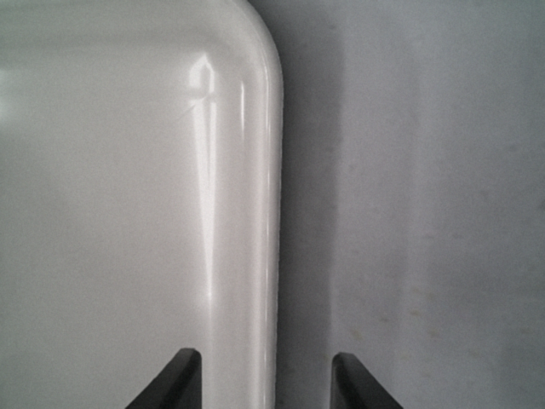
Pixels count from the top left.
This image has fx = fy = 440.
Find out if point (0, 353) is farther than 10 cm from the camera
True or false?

True

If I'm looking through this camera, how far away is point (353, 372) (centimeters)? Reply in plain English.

Around 9.0 cm.

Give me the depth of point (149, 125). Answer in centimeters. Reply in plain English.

Close to 14.4 cm.

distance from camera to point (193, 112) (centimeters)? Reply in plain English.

The camera is 13.7 cm from point (193, 112).

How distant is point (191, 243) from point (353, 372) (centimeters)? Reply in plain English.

Somewhere around 7.5 cm.

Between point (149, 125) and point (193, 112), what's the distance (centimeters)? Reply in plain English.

Around 1.8 cm, point to point.

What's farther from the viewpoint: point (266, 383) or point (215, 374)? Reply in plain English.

Point (215, 374) is deeper.

